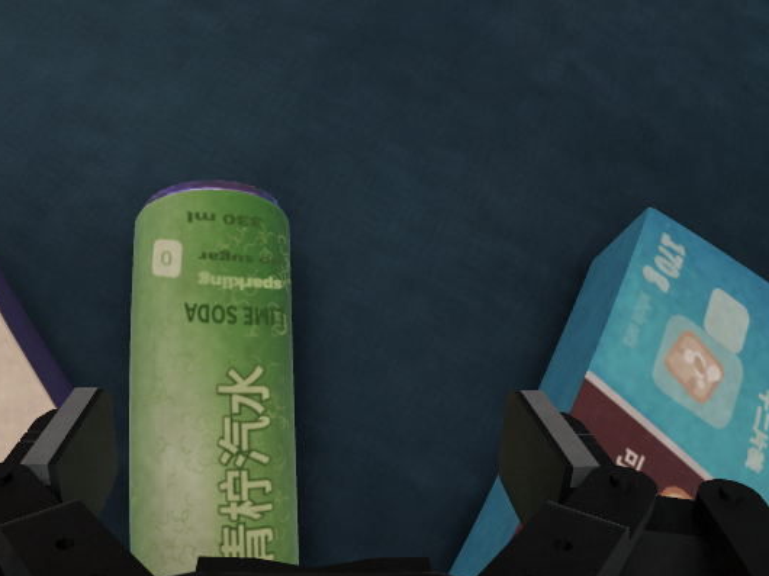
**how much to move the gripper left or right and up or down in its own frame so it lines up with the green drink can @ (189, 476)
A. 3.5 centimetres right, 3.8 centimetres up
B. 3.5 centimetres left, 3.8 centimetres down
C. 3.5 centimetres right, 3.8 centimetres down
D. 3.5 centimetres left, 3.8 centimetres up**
B. 3.5 centimetres left, 3.8 centimetres down

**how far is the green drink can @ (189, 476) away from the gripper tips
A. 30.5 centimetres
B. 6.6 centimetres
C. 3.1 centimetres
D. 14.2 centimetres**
B. 6.6 centimetres

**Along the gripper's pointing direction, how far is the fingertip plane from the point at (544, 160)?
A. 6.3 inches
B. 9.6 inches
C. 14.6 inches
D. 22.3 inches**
A. 6.3 inches

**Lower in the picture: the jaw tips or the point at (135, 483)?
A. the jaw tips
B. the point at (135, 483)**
B. the point at (135, 483)

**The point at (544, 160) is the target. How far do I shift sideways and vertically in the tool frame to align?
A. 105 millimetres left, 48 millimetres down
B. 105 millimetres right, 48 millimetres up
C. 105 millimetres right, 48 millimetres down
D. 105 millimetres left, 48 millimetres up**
B. 105 millimetres right, 48 millimetres up

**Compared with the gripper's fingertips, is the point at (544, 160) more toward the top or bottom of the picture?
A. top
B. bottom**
A. top

